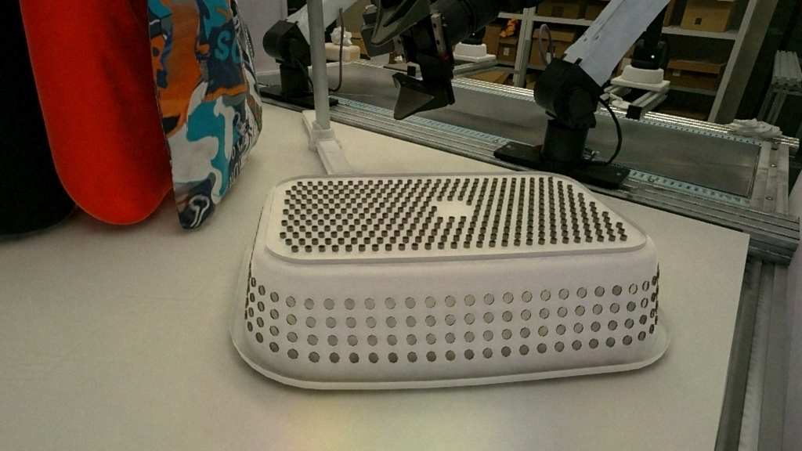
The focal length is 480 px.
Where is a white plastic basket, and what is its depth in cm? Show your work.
Position in the image: (554, 251)
Edges: (237, 283), (659, 276)
Size in pixels = sqrt((659 - 237)**2 + (283 - 276)**2) = 422 px
Real size ~ 31.4 cm
Distance = focal length * real size / size in pixels = 480 * 31.4 / 422 = 35.7 cm
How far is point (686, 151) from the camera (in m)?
0.882
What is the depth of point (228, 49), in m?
0.516
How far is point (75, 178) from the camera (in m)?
0.480
